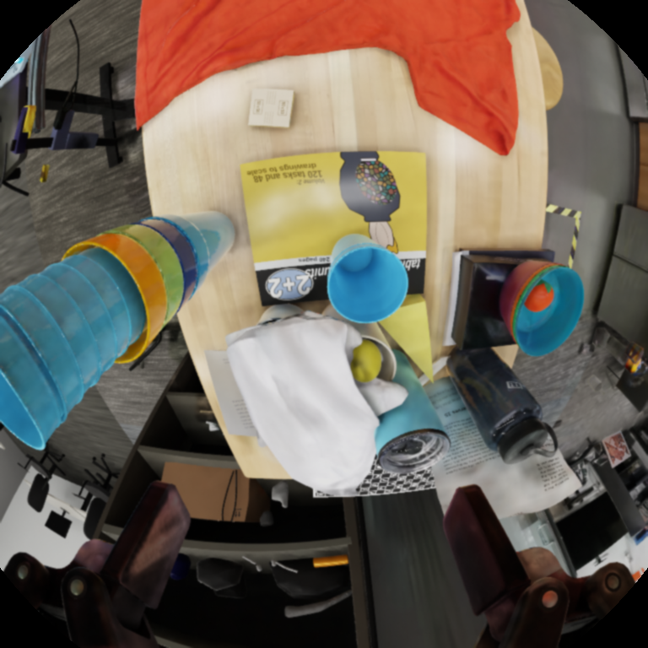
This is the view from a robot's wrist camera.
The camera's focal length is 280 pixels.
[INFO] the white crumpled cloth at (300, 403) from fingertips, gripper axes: Left: 2.6 cm, down: 11.4 cm and forward: 23.4 cm
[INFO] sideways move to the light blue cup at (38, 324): Left: 11.6 cm
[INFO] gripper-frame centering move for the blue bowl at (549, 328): Right: 32.6 cm and down: 1.7 cm
